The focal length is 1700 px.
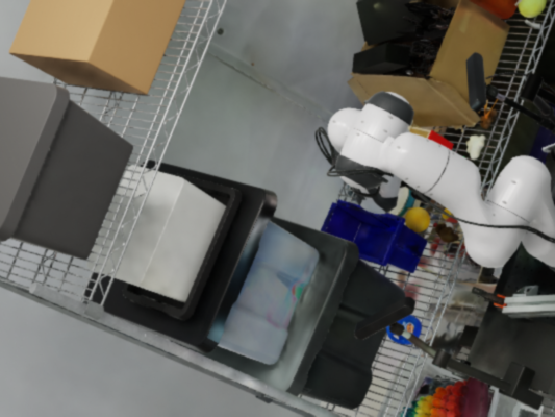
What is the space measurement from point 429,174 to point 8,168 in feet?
2.953

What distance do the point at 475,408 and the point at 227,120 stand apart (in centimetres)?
120.6

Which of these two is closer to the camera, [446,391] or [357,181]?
[357,181]

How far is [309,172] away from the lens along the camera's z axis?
545.3cm

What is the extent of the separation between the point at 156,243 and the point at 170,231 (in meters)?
0.045

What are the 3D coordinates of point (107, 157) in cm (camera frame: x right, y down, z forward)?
(-37.5, -11.2, 375.0)

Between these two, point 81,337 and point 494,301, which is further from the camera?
point 81,337

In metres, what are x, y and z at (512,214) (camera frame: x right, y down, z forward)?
(0.501, 0.012, 3.618)

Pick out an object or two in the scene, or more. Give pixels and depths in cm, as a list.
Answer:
- dark grey tote (15,147): 366.0 cm

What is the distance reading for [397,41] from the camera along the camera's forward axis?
461.2cm

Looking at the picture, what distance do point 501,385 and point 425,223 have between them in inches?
25.01

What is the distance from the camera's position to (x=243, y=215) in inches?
161.44

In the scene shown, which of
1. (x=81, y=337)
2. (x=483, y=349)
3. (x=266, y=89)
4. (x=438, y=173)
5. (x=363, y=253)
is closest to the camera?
(x=438, y=173)

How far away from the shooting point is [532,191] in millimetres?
3621

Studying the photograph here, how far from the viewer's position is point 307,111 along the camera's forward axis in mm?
5422

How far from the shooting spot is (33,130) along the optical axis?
3629mm

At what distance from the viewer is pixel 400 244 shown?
4.387m

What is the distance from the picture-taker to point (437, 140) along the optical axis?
176.15 inches
